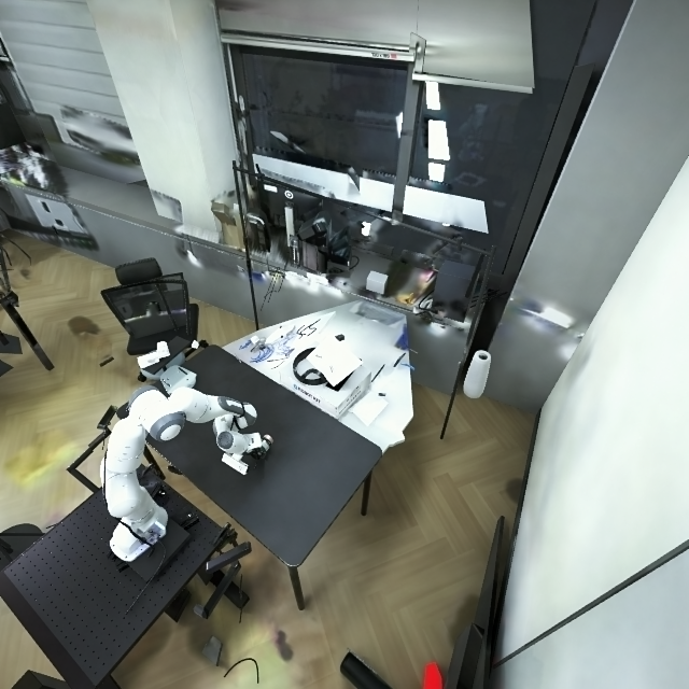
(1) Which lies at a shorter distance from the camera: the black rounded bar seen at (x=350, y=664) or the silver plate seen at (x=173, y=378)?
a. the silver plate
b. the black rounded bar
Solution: b
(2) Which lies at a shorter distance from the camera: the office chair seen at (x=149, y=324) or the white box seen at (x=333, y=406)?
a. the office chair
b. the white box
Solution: b
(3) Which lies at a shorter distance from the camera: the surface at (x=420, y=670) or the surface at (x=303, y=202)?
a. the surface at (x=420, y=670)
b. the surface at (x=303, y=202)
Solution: a
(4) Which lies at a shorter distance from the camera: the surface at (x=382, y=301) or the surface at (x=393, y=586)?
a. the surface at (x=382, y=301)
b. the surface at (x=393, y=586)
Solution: b
